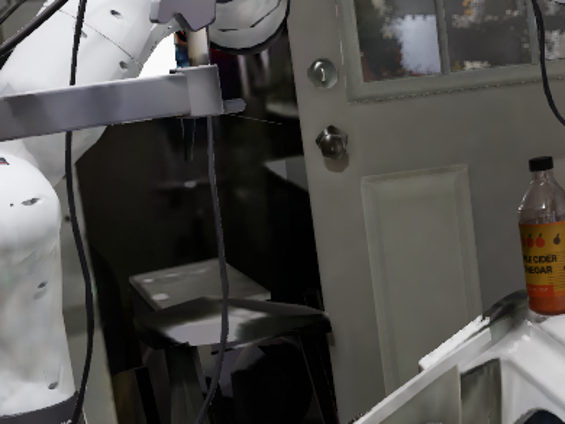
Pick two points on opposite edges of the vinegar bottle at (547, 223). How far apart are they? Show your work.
Real span ≈ 17.3 cm
Edge pixels: (541, 170), (559, 315)
Span in the image = √((559 - 541)² + (315 - 170)²) = 146 px
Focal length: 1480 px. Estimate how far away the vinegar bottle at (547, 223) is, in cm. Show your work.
Depth = focal length · real span / span in the image = 1480 · 17.3 / 146 = 175.4 cm
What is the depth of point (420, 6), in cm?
299.7
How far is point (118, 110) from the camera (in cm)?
93.2
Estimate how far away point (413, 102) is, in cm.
303.3
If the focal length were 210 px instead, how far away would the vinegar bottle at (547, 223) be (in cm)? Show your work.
Depth = focal length · real span / span in the image = 210 · 17.3 / 146 = 24.9 cm
